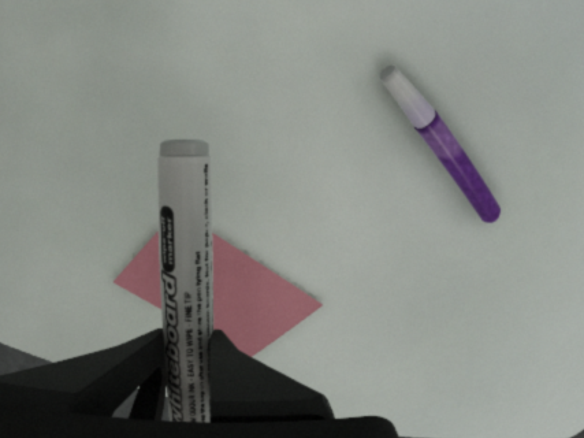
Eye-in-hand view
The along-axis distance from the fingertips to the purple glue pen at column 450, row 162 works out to 9.1 cm.
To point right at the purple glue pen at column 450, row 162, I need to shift 13.4 cm right and 5.1 cm up.
